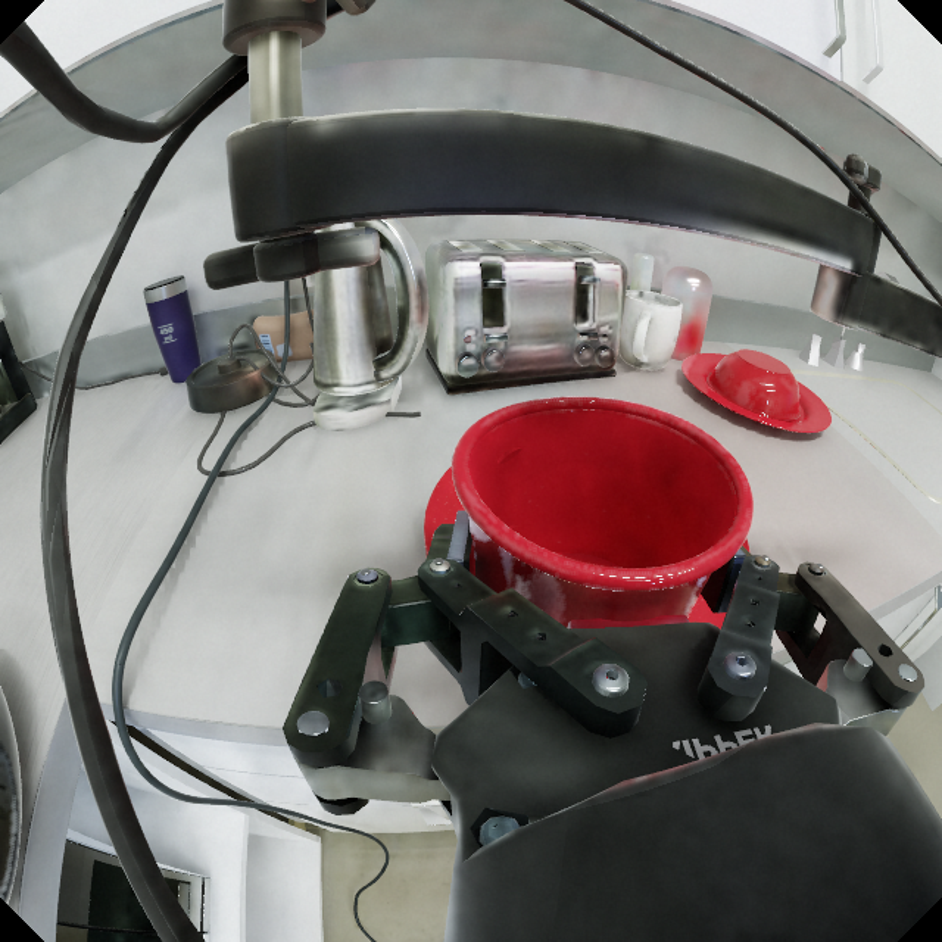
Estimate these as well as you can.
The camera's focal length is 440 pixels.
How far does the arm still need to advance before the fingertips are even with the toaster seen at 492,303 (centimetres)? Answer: 39.0 cm.
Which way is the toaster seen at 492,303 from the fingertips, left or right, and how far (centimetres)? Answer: Left 3.9 cm.
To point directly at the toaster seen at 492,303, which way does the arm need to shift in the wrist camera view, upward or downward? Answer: Up.
